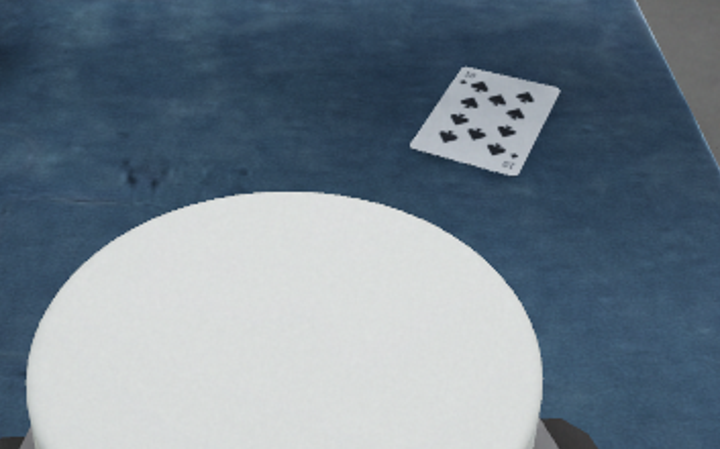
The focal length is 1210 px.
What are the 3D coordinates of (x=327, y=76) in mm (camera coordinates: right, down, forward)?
(-18, -81, 659)

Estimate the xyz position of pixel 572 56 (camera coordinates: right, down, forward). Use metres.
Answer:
(0.120, -0.095, 0.684)

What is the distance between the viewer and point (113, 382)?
0.398ft

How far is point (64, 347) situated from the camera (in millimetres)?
125

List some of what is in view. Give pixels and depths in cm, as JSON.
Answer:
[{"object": "white playing card", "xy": [457, 125], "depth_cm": 62.2}]

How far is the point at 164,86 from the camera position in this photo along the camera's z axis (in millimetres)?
645

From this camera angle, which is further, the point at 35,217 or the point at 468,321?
the point at 35,217

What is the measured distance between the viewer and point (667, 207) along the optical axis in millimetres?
581

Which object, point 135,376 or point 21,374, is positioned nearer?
point 135,376

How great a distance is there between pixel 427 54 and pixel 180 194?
7.16 inches

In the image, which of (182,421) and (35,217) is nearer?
(182,421)

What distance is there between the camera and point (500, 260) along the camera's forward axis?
21.51 inches

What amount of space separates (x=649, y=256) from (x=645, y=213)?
31 mm

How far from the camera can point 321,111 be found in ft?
2.08

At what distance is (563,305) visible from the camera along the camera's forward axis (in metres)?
0.53

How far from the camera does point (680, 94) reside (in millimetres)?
658

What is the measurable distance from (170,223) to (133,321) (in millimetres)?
17

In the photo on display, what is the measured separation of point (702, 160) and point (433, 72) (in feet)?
0.49
